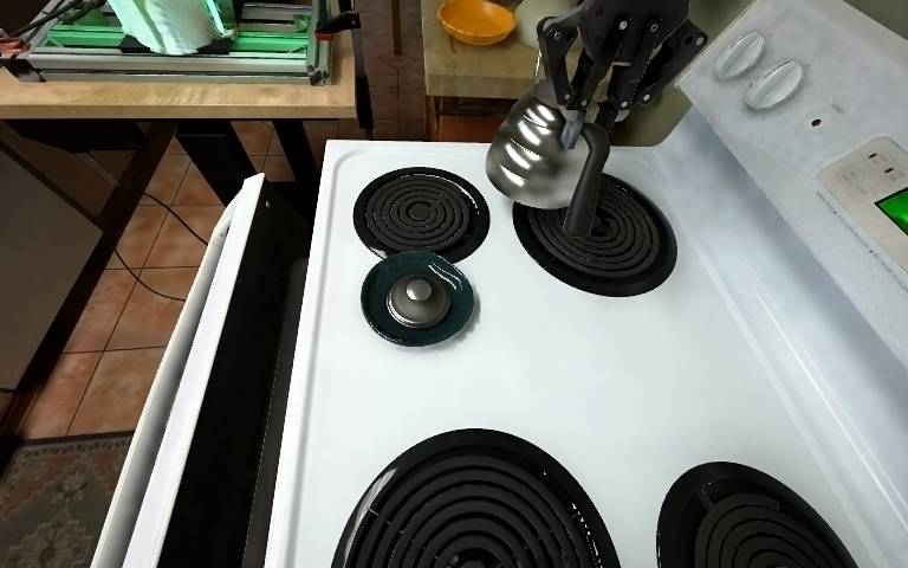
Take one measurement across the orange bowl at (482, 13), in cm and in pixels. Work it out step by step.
Real size ≈ 17.5 cm
Endpoints: (442, 22), (516, 22)
Size in the image = 516 − 442 = 74 px
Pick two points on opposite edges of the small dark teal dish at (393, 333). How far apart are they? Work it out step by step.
Real size ≈ 13.0 cm
Endpoints: (360, 299), (474, 299)
Size in the image = 474 − 360 = 114 px
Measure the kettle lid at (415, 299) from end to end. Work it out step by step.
Real size ≈ 7.4 cm
Endpoints: (386, 299), (450, 299)
Size in the image = 450 − 386 = 64 px
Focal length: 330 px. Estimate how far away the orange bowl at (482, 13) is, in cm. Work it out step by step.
Distance from the camera = focal length × real size / size in the image = 330 × 17.5 / 74 = 78.0 cm
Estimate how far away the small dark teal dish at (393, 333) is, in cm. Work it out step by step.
Distance from the camera = focal length × real size / size in the image = 330 × 13.0 / 114 = 37.6 cm
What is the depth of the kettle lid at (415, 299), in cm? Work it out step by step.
Distance from the camera = focal length × real size / size in the image = 330 × 7.4 / 64 = 38.2 cm
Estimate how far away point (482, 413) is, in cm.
34.7
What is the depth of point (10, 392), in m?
1.010
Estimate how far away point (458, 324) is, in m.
0.379
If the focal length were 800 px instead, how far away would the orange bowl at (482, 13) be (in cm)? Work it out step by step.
Distance from the camera = focal length × real size / size in the image = 800 × 17.5 / 74 = 189.2 cm
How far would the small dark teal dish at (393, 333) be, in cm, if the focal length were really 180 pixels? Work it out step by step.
Distance from the camera = focal length × real size / size in the image = 180 × 13.0 / 114 = 20.5 cm
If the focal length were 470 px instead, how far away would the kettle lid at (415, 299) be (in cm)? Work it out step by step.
Distance from the camera = focal length × real size / size in the image = 470 × 7.4 / 64 = 54.3 cm
